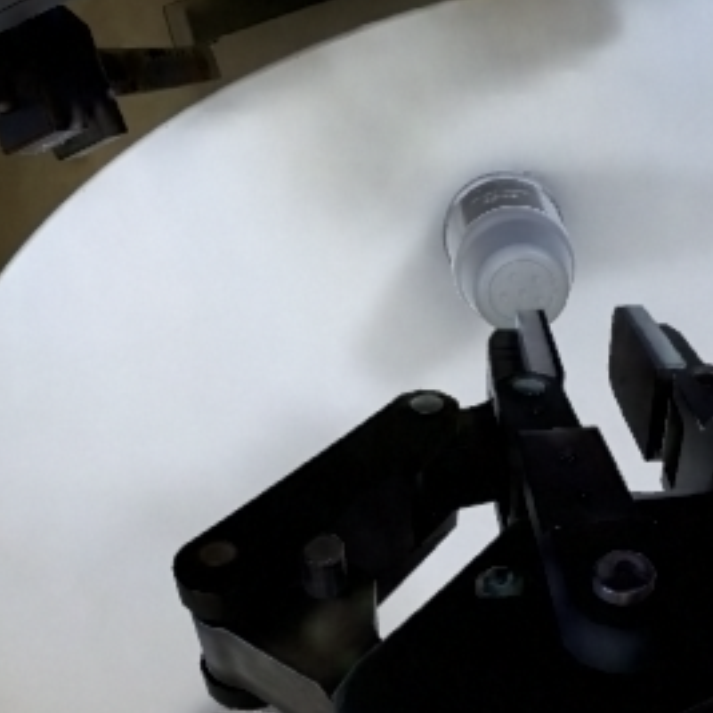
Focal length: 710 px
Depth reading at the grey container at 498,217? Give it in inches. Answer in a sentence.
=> The z-distance from the camera to the grey container at 498,217 is 8.2 in.
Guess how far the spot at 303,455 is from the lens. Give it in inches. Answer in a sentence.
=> From where the picture was taken, the spot at 303,455 is about 12.4 in away.
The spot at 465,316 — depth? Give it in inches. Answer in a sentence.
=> The spot at 465,316 is at a depth of 10.9 in.
